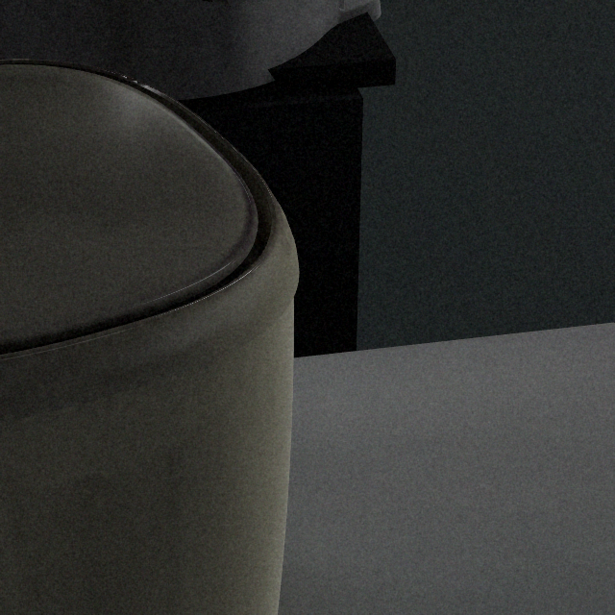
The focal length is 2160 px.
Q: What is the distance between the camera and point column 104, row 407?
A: approx. 44 cm
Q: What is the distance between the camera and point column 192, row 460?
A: approx. 46 cm
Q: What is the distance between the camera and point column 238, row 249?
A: approx. 46 cm
